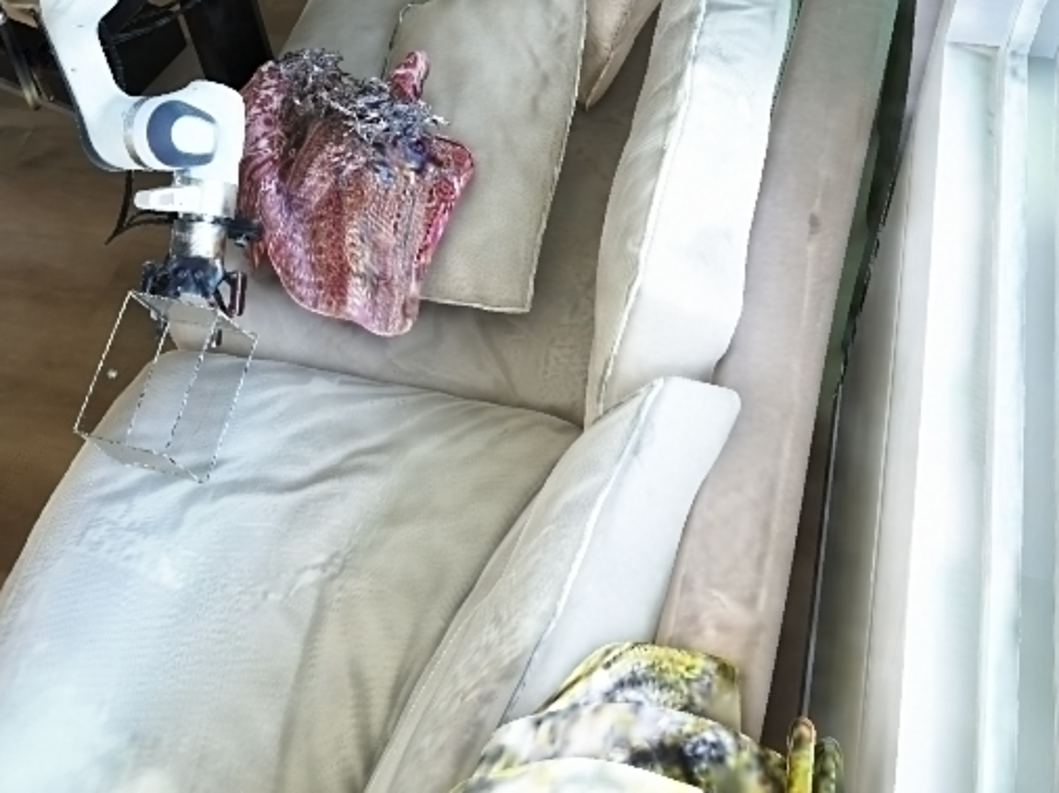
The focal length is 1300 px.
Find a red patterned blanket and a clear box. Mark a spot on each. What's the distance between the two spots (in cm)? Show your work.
Red patterned blanket: at (325, 206), depth ≈ 176.9 cm
Clear box: at (160, 356), depth ≈ 162.3 cm
Difference in the image plane ≈ 28.3 cm
Depth difference = 176.9 - 162.3 = 14.6 cm
Total distance = √(difference in the image plane² + depth difference²) = √(28.3² + 14.6²) = 31.8 cm
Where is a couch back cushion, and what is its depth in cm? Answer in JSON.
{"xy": [639, 306], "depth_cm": 132.8}
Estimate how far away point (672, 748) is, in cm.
109.9
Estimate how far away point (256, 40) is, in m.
2.168
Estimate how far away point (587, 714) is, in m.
1.151
